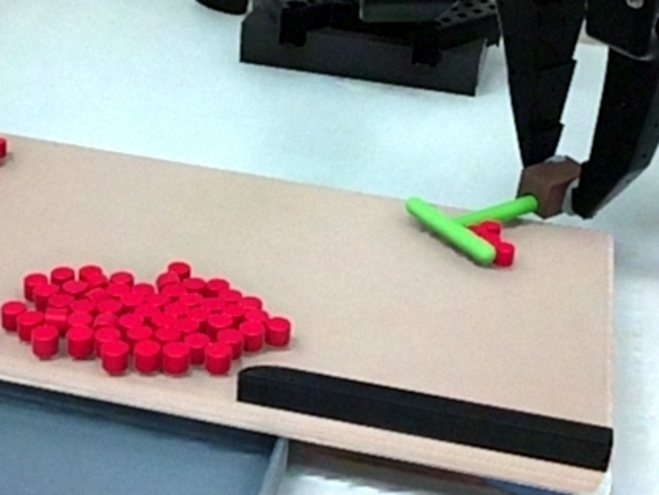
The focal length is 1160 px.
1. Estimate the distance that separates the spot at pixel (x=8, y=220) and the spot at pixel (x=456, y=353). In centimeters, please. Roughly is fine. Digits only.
13
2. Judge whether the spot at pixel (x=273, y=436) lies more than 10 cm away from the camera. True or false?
true
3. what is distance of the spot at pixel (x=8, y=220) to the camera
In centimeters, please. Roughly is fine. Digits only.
31
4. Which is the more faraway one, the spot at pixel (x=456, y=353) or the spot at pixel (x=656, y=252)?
spot at pixel (x=656, y=252)
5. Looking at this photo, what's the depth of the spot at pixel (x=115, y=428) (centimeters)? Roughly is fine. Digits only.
26
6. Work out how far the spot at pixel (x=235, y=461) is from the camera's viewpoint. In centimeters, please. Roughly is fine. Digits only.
25
